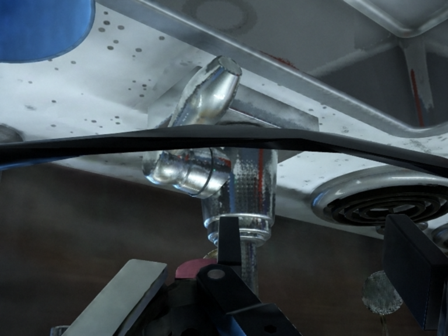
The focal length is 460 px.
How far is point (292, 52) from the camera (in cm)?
23.3
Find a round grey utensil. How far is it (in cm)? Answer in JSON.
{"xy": [385, 294], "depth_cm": 43.1}
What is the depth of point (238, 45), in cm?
21.2
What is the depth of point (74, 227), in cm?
33.1
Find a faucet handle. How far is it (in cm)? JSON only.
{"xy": [201, 93], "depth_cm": 19.5}
